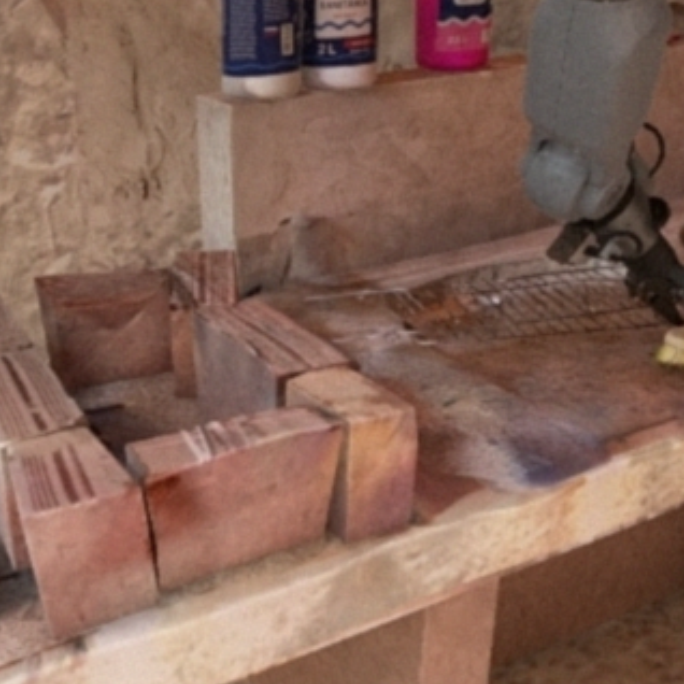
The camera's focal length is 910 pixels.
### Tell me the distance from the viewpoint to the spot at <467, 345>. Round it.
~126 cm.

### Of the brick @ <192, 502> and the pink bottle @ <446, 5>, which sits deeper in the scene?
The pink bottle.

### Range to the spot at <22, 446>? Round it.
~69 cm.

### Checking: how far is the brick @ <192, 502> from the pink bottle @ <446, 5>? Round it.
~92 cm.

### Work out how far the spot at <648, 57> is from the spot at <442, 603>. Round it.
~53 cm.

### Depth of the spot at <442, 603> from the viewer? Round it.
~94 cm.

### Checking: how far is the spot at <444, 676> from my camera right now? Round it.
~99 cm.

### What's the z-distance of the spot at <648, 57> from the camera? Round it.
~83 cm.

